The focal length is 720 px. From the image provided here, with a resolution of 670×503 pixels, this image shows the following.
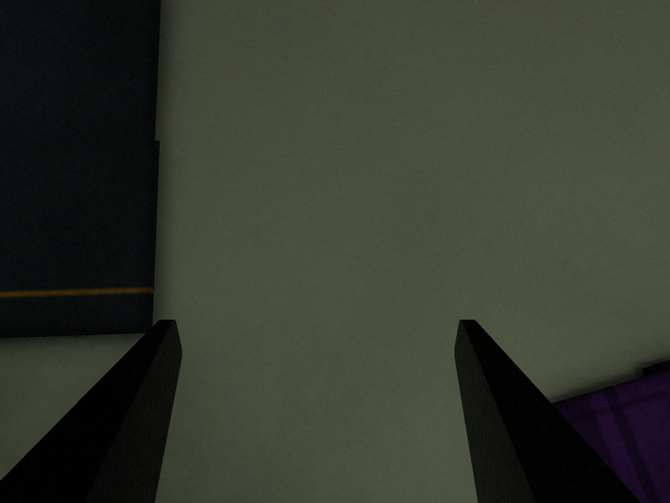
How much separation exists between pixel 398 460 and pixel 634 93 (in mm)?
199

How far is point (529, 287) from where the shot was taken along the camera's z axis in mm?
291

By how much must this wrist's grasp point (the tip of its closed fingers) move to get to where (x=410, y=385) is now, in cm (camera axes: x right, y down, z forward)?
(3.2, 3.6, 14.5)

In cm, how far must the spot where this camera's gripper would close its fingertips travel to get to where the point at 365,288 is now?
15.9

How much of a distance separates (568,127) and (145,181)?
0.608ft

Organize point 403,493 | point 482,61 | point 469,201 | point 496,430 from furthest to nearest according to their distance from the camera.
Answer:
point 482,61 > point 469,201 > point 403,493 > point 496,430

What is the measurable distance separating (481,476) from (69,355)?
0.650 ft

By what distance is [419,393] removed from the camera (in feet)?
0.896

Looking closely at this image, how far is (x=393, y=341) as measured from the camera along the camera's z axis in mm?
280

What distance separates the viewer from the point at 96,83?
30.5 cm

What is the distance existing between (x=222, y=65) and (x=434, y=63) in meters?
0.096

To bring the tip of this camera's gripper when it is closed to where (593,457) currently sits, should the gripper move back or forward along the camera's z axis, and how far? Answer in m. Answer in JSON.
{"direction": "back", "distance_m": 0.034}

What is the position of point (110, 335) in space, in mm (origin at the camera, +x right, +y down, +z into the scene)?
(-86, 32, 274)

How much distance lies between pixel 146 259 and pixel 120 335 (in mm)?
31

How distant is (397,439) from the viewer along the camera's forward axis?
0.874 feet

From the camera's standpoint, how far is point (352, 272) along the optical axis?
0.948 feet

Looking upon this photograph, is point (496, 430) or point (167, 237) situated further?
point (167, 237)

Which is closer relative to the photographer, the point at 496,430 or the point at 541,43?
the point at 496,430

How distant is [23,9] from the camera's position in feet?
1.029

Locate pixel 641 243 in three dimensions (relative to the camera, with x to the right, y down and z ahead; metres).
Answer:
(0.129, -0.003, 0.301)

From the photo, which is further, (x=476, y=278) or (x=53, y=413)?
(x=476, y=278)

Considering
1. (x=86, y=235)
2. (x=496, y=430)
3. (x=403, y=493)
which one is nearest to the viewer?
(x=496, y=430)

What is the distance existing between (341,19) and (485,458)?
0.861ft

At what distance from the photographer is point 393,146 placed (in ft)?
1.020

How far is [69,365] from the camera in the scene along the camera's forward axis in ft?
0.882

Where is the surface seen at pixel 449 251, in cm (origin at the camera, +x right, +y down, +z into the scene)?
(4.7, 0.0, 29.5)

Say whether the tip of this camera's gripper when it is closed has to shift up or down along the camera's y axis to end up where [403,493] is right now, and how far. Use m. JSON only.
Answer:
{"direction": "down", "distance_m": 0.073}
